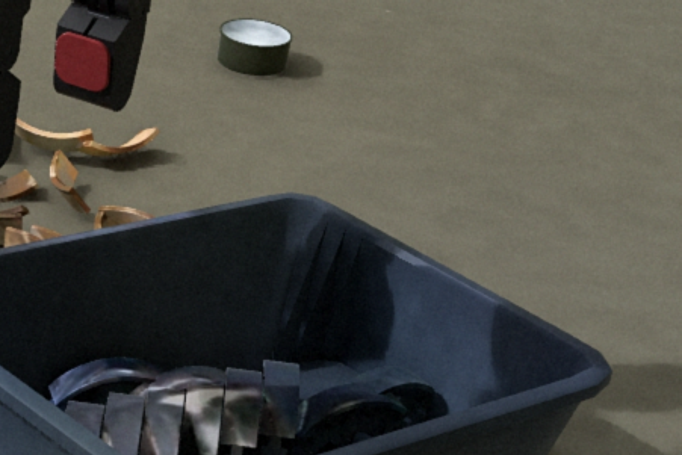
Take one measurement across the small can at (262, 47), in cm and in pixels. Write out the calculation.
Real span ~ 5.8 cm
Edges: (219, 44), (288, 49)
Span in the image = sqrt((288 - 219)**2 + (49 - 44)**2) = 69 px
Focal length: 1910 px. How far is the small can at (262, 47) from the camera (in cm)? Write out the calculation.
Depth = focal length * real span / span in the image = 1910 * 5.8 / 69 = 160.6 cm
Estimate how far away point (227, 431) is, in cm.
106.5
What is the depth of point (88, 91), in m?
1.07
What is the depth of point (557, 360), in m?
1.06
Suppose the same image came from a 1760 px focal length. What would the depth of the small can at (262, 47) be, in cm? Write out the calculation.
Depth = focal length * real span / span in the image = 1760 * 5.8 / 69 = 147.9 cm
